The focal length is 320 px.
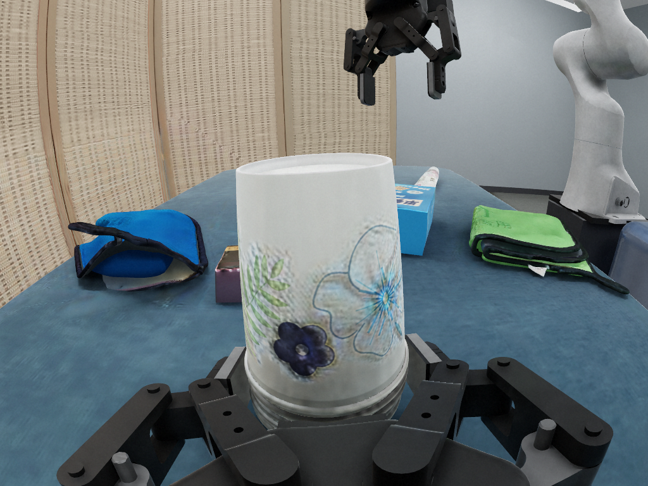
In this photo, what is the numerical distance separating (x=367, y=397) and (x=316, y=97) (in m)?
1.290

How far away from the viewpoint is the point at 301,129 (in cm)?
123.8

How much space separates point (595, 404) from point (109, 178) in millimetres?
1093

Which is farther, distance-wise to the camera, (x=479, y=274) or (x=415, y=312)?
(x=479, y=274)

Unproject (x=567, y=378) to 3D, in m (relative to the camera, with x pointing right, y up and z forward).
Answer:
(0.158, -0.088, 0.148)

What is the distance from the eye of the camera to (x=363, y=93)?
338 millimetres

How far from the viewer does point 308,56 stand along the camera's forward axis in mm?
1124

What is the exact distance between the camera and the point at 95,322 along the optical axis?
8.61 inches

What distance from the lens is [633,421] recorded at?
0.100m

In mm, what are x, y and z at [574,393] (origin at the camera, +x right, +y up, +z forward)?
(155, -93, 136)

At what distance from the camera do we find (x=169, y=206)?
570 mm

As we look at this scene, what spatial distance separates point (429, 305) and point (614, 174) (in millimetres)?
522

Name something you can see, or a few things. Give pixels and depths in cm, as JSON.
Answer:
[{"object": "green cloth", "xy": [536, 235], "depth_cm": 29.9}, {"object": "blue cloth", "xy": [166, 257], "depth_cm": 29.0}]

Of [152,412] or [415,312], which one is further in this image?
[415,312]

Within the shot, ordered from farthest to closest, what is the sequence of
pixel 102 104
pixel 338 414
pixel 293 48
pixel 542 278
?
pixel 293 48, pixel 102 104, pixel 542 278, pixel 338 414

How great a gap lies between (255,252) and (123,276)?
27.6cm

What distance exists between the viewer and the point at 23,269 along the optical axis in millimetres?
480

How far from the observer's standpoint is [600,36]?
0.322m
